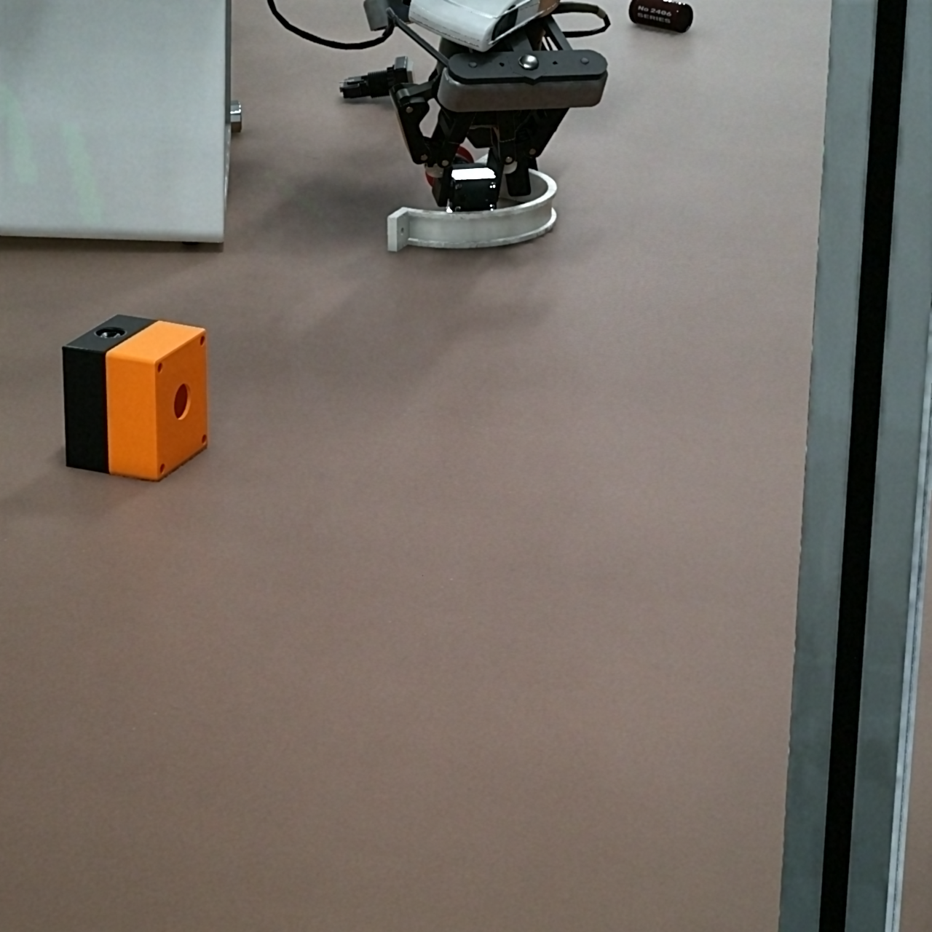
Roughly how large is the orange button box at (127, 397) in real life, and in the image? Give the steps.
Physical size ~ 9.1 cm
Edges: (64, 398), (207, 396)
Size in pixels = sqrt((207 - 64)**2 + (398 - 396)**2) = 143 px
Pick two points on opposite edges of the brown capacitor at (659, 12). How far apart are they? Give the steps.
Physical size ~ 6.5 cm
Edges: (629, 6), (692, 20)
Size in pixels = sqrt((692 - 629)**2 + (20 - 6)**2) = 65 px
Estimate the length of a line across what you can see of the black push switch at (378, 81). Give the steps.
Physical size ~ 6.7 cm
Edges: (343, 97), (413, 67)
Size in pixels = sqrt((413 - 343)**2 + (97 - 67)**2) = 76 px
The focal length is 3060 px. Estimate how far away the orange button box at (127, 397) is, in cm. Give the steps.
Distance = focal length * physical size / size in pixels = 3060 * 9.1 / 143 = 194.7 cm
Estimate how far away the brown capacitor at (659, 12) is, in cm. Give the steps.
Distance = focal length * physical size / size in pixels = 3060 * 6.5 / 65 = 306.0 cm
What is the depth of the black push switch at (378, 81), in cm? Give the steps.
Distance = focal length * physical size / size in pixels = 3060 * 6.7 / 76 = 269.8 cm
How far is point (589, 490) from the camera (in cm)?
185.8
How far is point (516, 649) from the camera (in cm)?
164.1
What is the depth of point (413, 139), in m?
2.28
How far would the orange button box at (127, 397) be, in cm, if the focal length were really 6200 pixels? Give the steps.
Distance = focal length * physical size / size in pixels = 6200 * 9.1 / 143 = 394.5 cm
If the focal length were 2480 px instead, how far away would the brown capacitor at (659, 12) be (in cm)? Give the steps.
Distance = focal length * physical size / size in pixels = 2480 * 6.5 / 65 = 248.0 cm
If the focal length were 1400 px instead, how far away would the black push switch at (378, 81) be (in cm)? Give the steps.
Distance = focal length * physical size / size in pixels = 1400 * 6.7 / 76 = 123.4 cm
